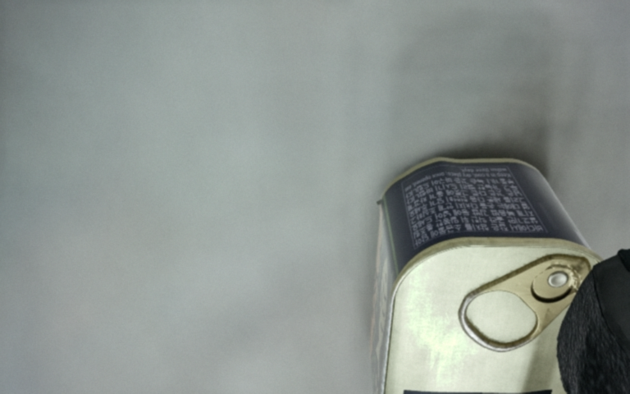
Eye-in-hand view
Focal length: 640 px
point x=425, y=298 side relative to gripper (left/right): Right.
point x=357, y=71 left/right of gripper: Right.
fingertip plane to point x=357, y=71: 0.09 m.
